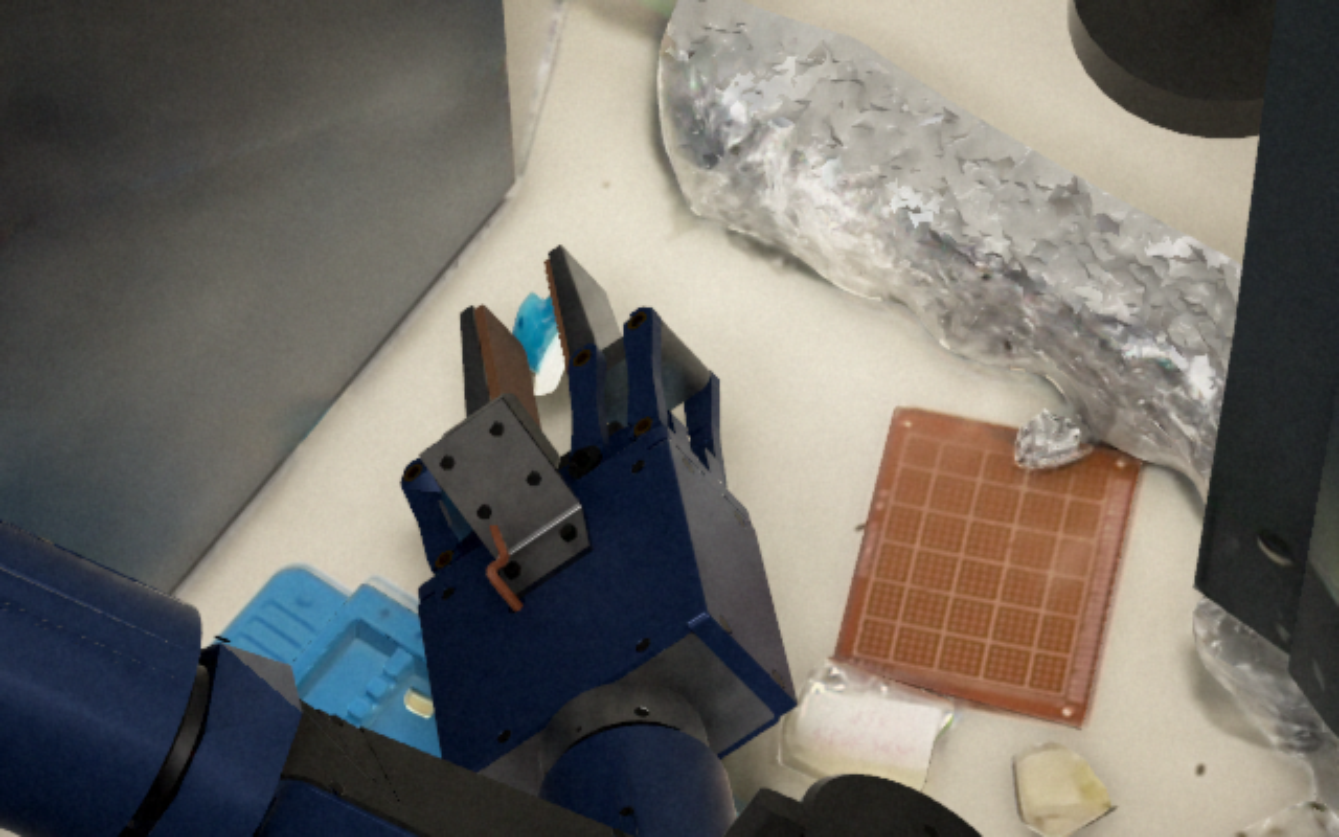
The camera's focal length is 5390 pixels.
(1) Before I do anything, I need to know how wide the crumpled foil ball at (1063, 438) is.
Solution: Around 0.02 m, I'd say.
(2) please estimate depth for the brown perfboard at (967, 528)
Solution: Around 1.51 m.
(3) Taking depth into account, what's the distance between the brown perfboard at (967, 528) and the crumpled foil ball at (1063, 438)?
Solution: Roughly 0.04 m in a straight line.
